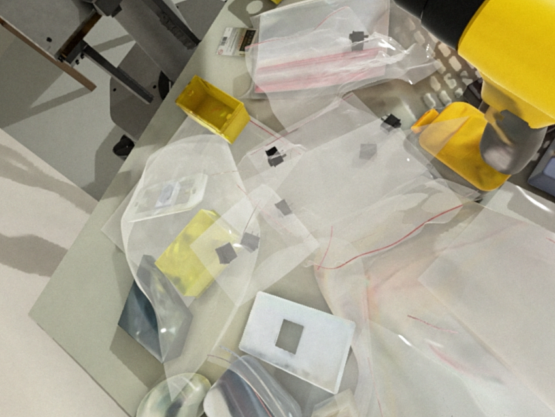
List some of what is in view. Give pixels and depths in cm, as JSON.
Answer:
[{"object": "clear plastic bag", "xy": [276, 67], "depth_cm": 41.7}, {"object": "label card", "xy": [235, 40], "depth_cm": 47.1}]

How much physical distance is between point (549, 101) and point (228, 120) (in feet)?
0.99

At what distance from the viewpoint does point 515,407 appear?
0.881 feet

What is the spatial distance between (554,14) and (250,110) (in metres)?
0.33

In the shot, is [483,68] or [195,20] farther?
[195,20]

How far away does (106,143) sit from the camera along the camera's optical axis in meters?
1.43

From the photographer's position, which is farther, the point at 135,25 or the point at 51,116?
the point at 51,116

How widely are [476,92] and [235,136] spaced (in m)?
0.28

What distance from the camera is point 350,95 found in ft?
1.38

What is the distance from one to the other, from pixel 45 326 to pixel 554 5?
590mm

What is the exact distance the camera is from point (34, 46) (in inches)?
47.90

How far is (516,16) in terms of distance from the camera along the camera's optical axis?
0.608 ft

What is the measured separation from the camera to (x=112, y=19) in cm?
157.8

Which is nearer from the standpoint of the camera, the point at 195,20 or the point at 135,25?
the point at 135,25

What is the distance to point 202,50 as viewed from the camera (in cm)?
48.5

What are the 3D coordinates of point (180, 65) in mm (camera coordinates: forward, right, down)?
(863, -256, -376)

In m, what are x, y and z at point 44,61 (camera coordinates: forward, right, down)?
(1.619, -1.163, -0.730)

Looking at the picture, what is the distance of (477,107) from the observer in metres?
0.38
